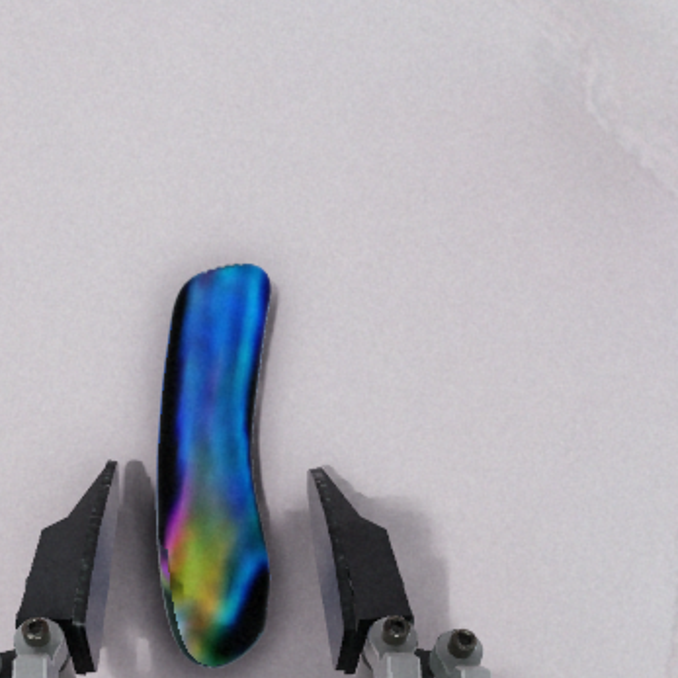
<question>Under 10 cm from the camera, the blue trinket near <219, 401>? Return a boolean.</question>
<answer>False</answer>
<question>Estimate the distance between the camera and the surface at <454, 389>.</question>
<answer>20.1 cm</answer>
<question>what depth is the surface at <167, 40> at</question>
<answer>19.4 cm</answer>
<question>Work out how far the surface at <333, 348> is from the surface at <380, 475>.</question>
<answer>4.2 cm</answer>
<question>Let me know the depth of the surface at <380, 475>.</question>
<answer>19.1 cm</answer>
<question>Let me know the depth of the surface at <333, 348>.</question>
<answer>19.3 cm</answer>
